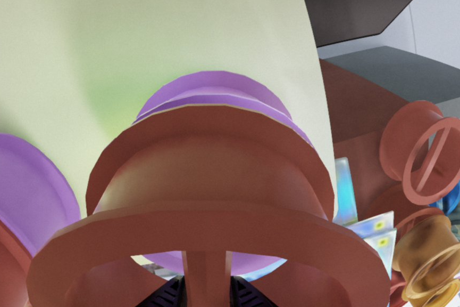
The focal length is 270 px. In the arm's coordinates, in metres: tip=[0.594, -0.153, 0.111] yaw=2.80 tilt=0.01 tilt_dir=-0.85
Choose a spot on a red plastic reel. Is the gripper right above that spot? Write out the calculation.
Red plastic reel: pixel (448, 155)
Where the gripper would land: (211, 172)
Gap right in the picture ≈ 0.333 m
Gap up in the picture ≈ -0.042 m (measured parallel to the ground, though from here the point appears above the landing spot)
Picture right, in the arm's axes = (cos(yaw), sin(yaw)) = (cos(2.80), sin(2.80)) = (-0.942, 0.335)
Picture up, in the arm's axes = (-sin(yaw), cos(yaw)) = (-0.335, -0.942)
Move = gap right × picture right + gap up × picture up = 0.333 × (-0.942, 0.335) + (-0.042) × (-0.335, -0.942) = (-0.300, 0.151) m
New position = tip + move = (0.594, -0.153) + (-0.300, 0.151) = (0.294, -0.002) m
Length of the move = √((-0.300)² + 0.151²) = 0.336 m
Lined up (within 0.02 m)? 0.336 ≥ 0.02, so no
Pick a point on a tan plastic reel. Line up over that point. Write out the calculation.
Tan plastic reel: pixel (433, 238)
Where the gripper would land: (211, 172)
Gap right in the picture ≈ 0.301 m
Gap up in the picture ≈ -0.134 m
Picture right, in the arm's axes = (cos(yaw), sin(yaw)) = (cos(2.80), sin(2.80)) = (-0.942, 0.335)
Picture up, in the arm's axes = (-sin(yaw), cos(yaw)) = (-0.335, -0.942)
Move = gap right × picture right + gap up × picture up = 0.301 × (-0.942, 0.335) + (-0.134) × (-0.335, -0.942) = (-0.239, 0.227) m
New position = tip + move = (0.594, -0.153) + (-0.239, 0.227) = (0.355, 0.074) m
Length of the move = √((-0.239)² + 0.227²) = 0.330 m
Lined up before moving (within 0.02 m)? 0.330 ≥ 0.02, so no
